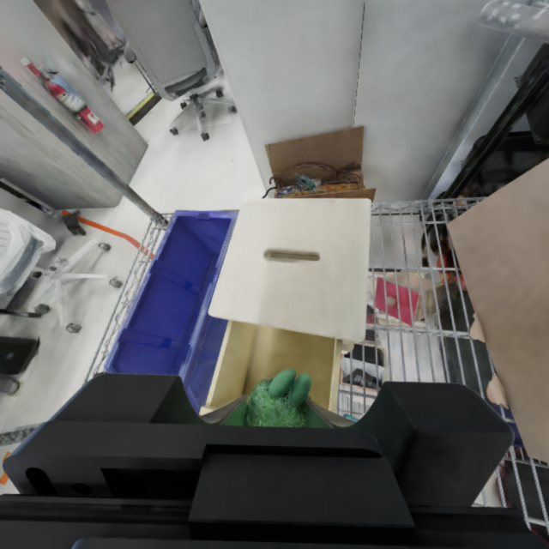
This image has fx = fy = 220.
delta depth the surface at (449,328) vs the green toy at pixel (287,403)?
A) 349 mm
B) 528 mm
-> B) 528 mm
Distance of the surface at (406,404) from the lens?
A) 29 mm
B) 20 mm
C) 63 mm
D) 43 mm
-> D) 43 mm
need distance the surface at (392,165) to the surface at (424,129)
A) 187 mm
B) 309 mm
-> A) 187 mm
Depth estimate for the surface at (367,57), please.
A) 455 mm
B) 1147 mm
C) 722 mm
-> C) 722 mm
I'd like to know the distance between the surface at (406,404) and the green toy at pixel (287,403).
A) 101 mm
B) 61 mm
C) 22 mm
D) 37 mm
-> A) 101 mm
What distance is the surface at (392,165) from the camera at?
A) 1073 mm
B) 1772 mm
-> A) 1073 mm
